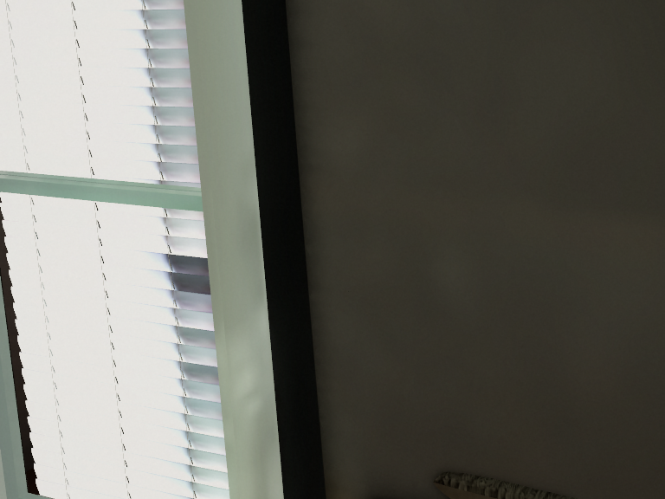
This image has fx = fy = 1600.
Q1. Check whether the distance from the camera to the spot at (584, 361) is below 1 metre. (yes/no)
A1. No.

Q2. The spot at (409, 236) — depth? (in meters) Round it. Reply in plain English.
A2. Somewhere near 3.2 metres.

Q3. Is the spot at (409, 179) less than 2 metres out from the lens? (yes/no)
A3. No.

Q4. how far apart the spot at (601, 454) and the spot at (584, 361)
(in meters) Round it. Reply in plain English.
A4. Straight line: 0.2 metres.

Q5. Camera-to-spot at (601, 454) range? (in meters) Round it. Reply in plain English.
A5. It's about 3.0 metres away.

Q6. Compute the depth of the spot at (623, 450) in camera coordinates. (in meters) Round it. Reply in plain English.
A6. 3.0 metres.

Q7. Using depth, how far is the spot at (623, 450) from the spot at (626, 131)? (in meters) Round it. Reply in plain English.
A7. It comes to 0.6 metres.

